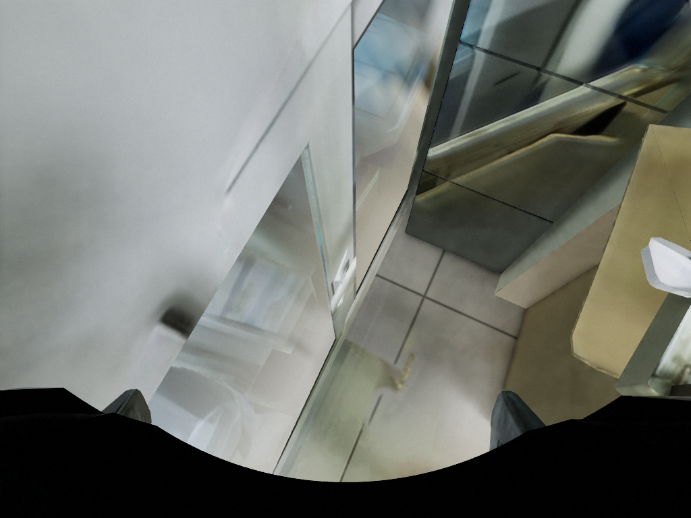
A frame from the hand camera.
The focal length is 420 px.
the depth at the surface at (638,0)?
16.2 inches.
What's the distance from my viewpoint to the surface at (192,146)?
6.2 inches.
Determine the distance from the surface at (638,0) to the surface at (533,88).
5.8 inches.
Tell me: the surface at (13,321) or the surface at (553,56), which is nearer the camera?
The surface at (13,321).
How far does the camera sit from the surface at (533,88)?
21.7 inches.
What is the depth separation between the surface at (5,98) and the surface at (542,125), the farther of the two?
19.9 inches.
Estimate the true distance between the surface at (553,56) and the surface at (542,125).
4.4 inches.
